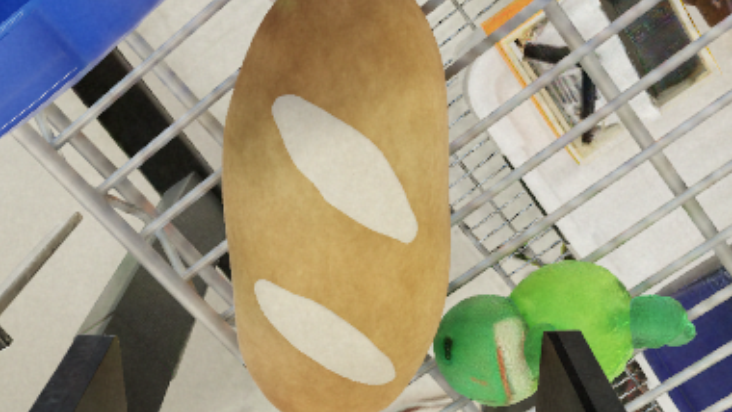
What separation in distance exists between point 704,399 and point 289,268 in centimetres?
67.5

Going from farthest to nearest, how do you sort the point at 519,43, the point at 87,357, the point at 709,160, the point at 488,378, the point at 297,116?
the point at 709,160, the point at 519,43, the point at 488,378, the point at 297,116, the point at 87,357

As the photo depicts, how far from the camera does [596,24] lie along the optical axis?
56.1 centimetres

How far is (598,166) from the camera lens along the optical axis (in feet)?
2.237

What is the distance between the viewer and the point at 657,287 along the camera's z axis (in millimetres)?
723

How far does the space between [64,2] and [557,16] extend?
0.147 metres

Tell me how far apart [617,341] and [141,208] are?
16.1 centimetres

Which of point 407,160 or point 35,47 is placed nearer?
point 35,47

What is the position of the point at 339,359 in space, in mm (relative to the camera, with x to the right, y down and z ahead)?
(-7, 41, 202)

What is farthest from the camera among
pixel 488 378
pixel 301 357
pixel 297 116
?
pixel 488 378

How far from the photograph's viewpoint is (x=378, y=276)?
191 mm

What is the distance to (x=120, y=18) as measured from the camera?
0.108 m

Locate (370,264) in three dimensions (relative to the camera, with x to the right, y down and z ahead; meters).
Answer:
(0.001, 0.015, 0.189)

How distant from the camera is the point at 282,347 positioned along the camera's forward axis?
0.669ft

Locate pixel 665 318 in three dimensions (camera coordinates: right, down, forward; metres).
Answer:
(0.091, 0.034, 0.227)

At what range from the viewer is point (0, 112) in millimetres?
146

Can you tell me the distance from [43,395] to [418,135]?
0.338 feet

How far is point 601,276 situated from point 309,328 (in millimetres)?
94

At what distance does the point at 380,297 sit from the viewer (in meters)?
0.193

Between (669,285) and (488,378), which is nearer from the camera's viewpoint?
(488,378)

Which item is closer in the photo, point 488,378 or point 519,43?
point 488,378

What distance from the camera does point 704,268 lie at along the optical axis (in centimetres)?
68.3
